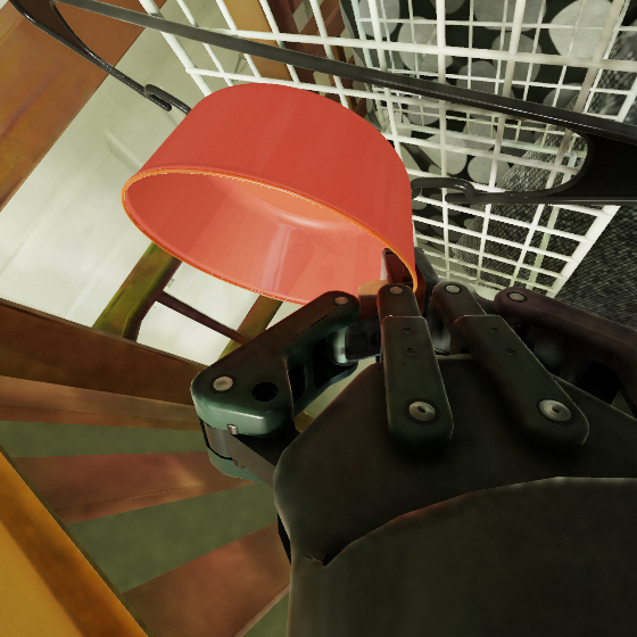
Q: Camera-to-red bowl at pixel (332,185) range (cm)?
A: 10.8 centimeters
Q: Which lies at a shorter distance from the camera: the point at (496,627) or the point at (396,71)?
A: the point at (496,627)
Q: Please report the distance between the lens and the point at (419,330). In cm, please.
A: 9.6 centimeters
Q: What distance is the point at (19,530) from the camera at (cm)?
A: 19.4 centimeters
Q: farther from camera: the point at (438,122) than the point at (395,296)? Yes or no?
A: yes
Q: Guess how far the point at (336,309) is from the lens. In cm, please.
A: 11.5 centimeters
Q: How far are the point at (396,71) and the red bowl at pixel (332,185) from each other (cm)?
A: 37.4 centimeters
